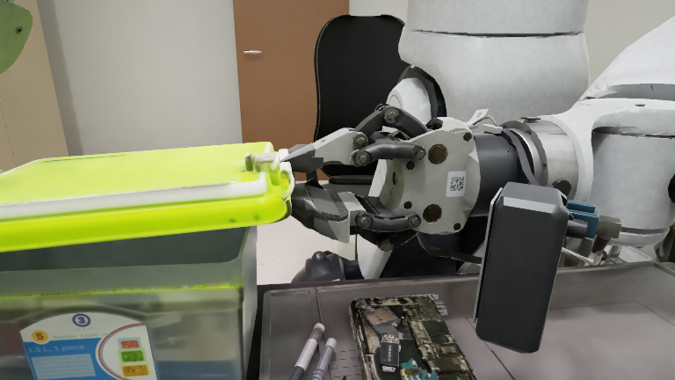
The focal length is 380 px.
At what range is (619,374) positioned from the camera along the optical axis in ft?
0.804

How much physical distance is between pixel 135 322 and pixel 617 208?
31.1 centimetres

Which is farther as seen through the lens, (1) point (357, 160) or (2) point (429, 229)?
(2) point (429, 229)

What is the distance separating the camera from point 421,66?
47.4 cm

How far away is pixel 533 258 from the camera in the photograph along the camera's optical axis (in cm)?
14.9

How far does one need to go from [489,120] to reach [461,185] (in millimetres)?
229

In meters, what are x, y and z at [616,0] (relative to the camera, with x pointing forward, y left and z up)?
(1.598, -1.174, 0.797)

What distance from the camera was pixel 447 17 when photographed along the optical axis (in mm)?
431

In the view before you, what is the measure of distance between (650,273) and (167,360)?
43.0 centimetres

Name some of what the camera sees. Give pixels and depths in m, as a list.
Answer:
- precision screwdriver (295, 373): 0.230 m

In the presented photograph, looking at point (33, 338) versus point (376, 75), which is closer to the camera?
point (33, 338)

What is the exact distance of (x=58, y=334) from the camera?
0.200m

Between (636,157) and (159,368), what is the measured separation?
0.322 metres

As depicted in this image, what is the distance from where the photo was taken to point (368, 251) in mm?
777

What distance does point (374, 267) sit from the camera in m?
0.773

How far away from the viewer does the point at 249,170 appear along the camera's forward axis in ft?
0.655

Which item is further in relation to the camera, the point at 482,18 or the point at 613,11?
the point at 613,11

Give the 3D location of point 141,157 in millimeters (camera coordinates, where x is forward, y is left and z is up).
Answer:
(250, 129, 21)
